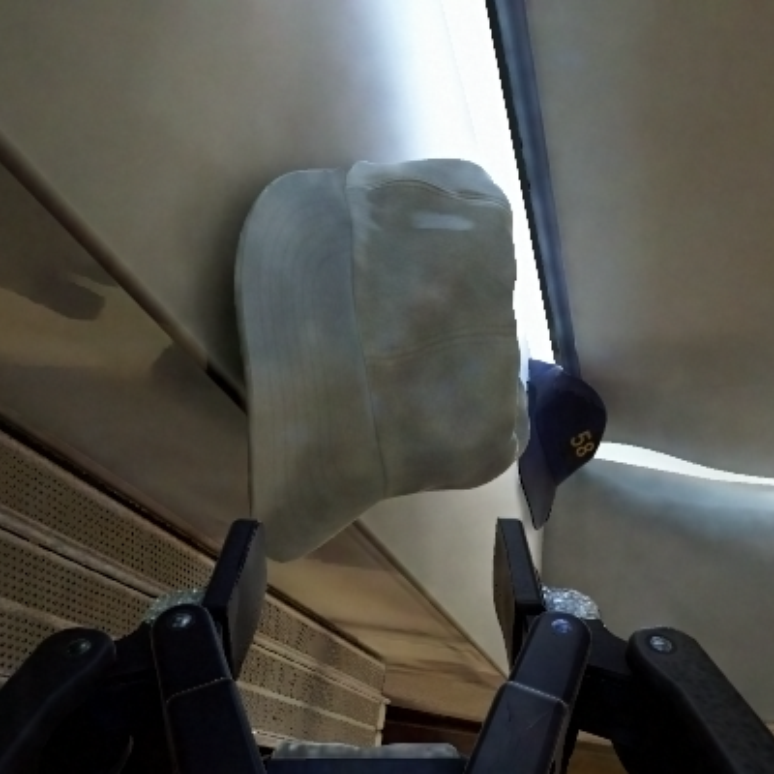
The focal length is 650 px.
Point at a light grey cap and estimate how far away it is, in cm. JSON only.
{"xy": [349, 353], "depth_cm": 26.3}
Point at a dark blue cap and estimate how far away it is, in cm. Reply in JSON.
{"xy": [558, 413], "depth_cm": 85.1}
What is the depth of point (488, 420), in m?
0.30
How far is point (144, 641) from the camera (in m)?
0.13
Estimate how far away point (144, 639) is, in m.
0.13
